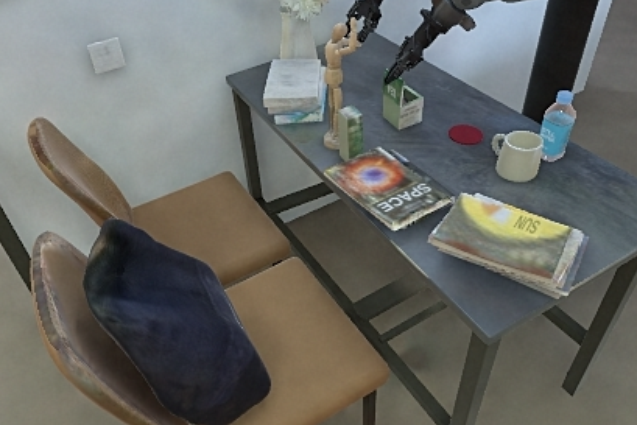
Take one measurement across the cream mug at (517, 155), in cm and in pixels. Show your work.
Real span ≈ 11.9 cm
Endpoints: (517, 131), (517, 181)
Apparent span = 181 - 131 = 50 px
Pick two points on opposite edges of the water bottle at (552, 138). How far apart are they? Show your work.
Real span ≈ 14.0 cm
Endpoints: (546, 160), (563, 104)
Apparent span = sqrt((563 - 546)^2 + (160 - 104)^2) = 59 px
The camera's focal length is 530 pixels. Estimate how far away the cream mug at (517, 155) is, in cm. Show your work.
Distance = focal length * real span / apparent span = 530 * 11.9 / 50 = 126.1 cm
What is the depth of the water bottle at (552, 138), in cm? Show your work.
Distance = focal length * real span / apparent span = 530 * 14.0 / 59 = 125.8 cm
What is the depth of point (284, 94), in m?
1.439
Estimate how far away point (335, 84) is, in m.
1.262
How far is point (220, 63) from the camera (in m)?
1.701
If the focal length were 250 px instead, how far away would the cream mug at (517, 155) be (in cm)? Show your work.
Distance = focal length * real span / apparent span = 250 * 11.9 / 50 = 59.5 cm
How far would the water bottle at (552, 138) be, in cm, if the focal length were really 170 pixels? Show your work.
Distance = focal length * real span / apparent span = 170 * 14.0 / 59 = 40.3 cm
